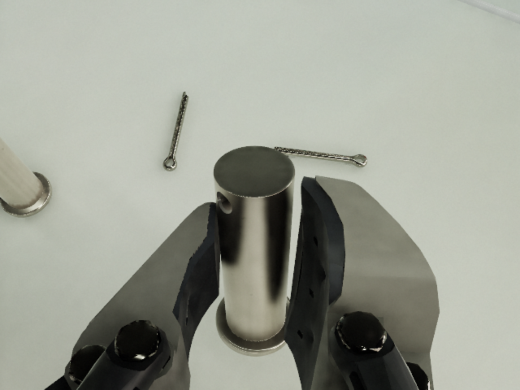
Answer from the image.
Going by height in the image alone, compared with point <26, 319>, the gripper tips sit higher.
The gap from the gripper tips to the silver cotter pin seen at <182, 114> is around 6.0 inches.
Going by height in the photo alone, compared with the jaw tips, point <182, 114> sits higher.
